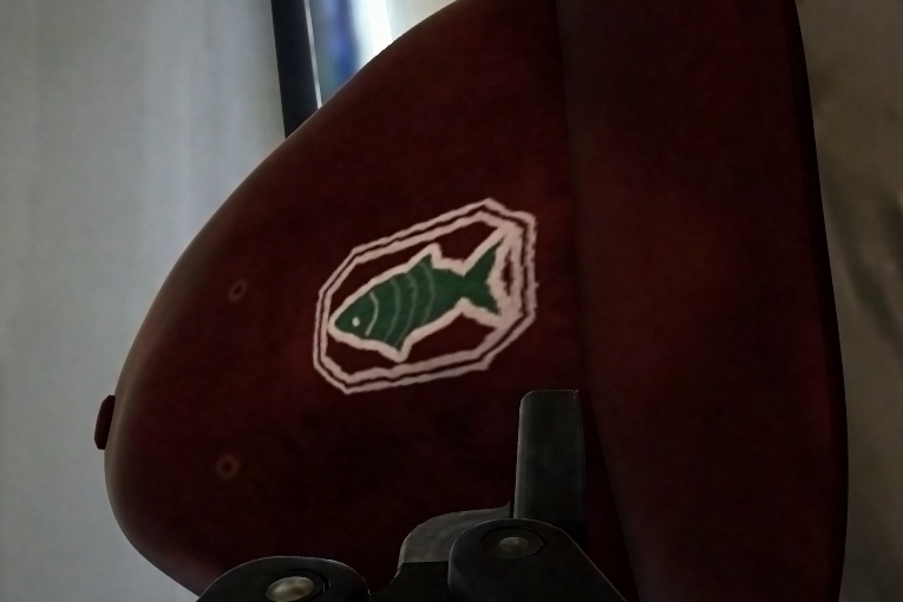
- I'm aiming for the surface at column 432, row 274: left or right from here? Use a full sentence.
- Relative to my fingers, the surface at column 432, row 274 is on my left.
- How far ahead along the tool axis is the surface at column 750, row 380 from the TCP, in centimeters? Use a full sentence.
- In the pointing direction, the distance still to close between the jaws and the surface at column 750, row 380 is 4.0 cm.
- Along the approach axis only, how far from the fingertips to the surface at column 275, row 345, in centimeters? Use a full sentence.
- For the fingertips to be even with the surface at column 275, row 345, the arm must advance 12.0 cm.
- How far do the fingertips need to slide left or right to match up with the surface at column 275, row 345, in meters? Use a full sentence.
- The horizontal offset in the image from the tool tip to the surface at column 275, row 345 is 0.093 m left.
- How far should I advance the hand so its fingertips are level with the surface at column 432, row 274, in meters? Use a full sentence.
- Along the gripper's pointing direction, the surface at column 432, row 274 lies ahead of the fingertips by 0.105 m.
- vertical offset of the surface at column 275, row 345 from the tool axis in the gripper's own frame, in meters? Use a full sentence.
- In the gripper's own frame, the vertical correction needed to align with the surface at column 275, row 345 is 0.030 m down.
